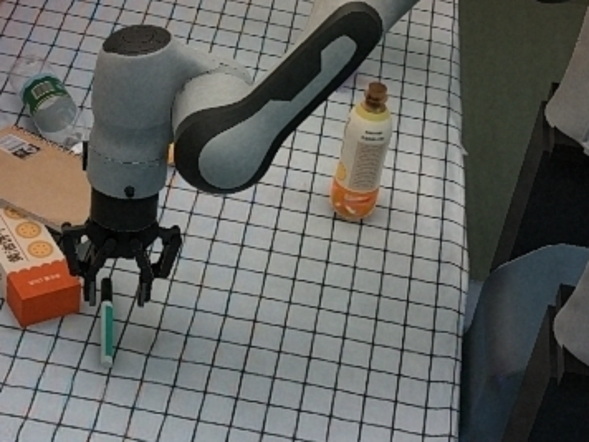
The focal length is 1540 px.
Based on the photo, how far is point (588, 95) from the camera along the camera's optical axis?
7.472 feet

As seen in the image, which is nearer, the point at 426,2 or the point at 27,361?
the point at 27,361

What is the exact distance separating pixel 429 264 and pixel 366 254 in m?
0.086

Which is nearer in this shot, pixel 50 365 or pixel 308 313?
pixel 50 365

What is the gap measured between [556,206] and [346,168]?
0.472 metres

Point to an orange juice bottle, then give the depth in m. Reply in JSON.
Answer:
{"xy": [373, 115], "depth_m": 2.014}

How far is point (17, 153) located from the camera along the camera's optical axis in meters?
2.035

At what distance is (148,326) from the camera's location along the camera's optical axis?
1891 millimetres

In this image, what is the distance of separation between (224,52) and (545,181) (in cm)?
53.6

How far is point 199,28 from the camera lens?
8.001 feet

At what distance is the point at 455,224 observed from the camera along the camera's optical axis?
2.151 metres

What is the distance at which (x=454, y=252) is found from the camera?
2.100m

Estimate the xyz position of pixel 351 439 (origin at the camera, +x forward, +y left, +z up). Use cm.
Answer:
(179.5, -6.7, -25.6)

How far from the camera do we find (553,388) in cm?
194.6

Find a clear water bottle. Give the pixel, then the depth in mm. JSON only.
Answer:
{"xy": [58, 123], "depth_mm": 2097}

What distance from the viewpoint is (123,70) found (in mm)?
1599

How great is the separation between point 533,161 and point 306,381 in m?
0.714

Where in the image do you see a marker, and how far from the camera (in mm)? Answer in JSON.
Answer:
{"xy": [108, 326], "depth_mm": 1860}

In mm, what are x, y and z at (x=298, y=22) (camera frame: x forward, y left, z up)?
(2501, -7, 322)

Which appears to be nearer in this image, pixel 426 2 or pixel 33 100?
pixel 33 100
